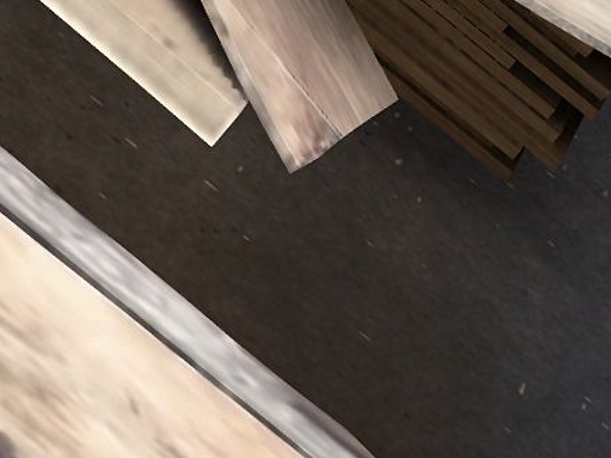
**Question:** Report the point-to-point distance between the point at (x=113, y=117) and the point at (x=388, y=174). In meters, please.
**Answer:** 0.24 m

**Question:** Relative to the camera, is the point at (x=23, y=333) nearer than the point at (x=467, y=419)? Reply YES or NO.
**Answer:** YES

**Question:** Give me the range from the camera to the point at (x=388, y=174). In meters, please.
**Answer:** 2.28 m

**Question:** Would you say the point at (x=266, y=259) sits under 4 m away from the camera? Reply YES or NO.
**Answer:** YES

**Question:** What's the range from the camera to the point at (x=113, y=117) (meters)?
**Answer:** 2.13 m

